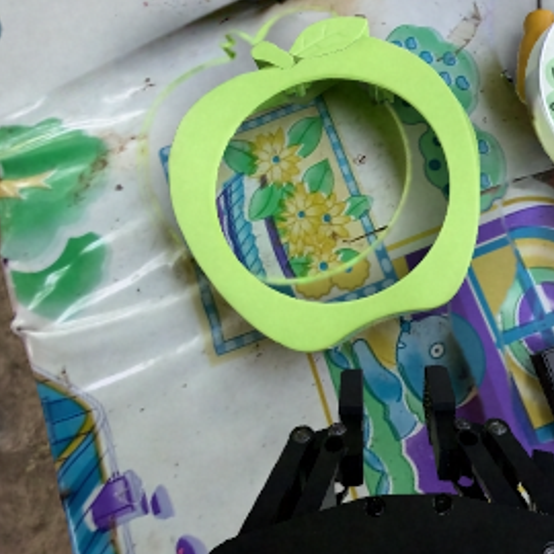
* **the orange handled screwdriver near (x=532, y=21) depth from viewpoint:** 21.5cm
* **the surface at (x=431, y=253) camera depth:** 20.3cm
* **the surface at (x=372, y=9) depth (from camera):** 26.5cm
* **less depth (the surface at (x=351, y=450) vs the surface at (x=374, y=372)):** the surface at (x=351, y=450)
